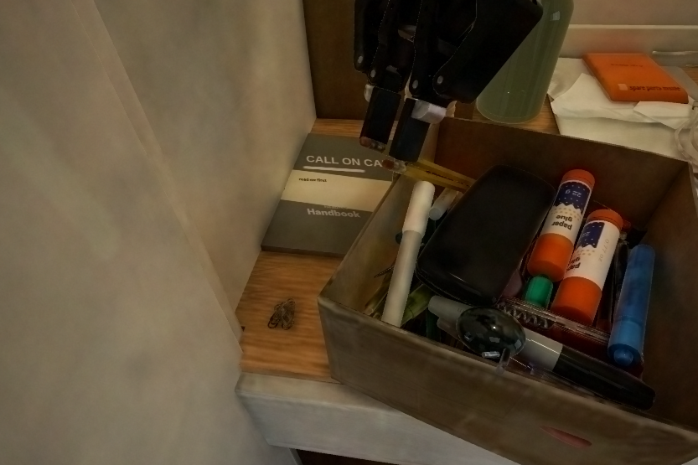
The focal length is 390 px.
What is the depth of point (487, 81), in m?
0.222
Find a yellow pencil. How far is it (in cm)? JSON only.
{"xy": [407, 171], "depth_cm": 28.3}
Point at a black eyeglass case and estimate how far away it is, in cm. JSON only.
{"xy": [507, 220], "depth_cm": 29.1}
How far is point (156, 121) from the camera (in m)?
0.224
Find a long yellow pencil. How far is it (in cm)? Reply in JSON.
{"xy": [463, 179], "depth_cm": 34.0}
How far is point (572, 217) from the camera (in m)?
0.302
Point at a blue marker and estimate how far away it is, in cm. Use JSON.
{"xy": [638, 301], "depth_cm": 24.7}
